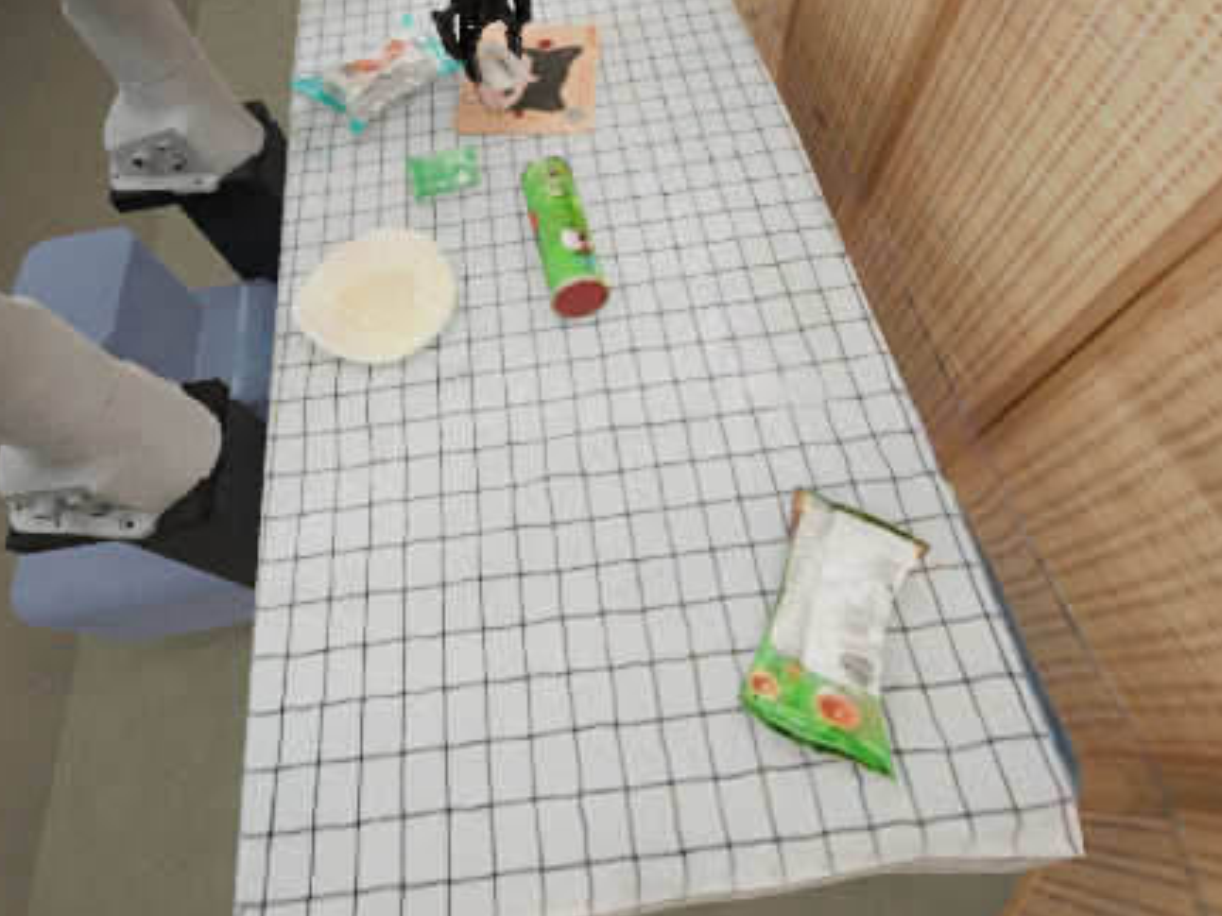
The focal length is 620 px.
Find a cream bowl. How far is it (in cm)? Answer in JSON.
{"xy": [370, 313], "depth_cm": 77.4}
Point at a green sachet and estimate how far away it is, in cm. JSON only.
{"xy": [426, 171], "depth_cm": 88.4}
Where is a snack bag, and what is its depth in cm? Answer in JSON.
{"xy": [803, 665], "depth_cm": 53.1}
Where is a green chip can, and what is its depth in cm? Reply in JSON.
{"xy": [559, 211], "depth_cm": 74.2}
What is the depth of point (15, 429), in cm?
50.8
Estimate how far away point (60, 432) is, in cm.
53.3
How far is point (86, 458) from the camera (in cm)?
56.8
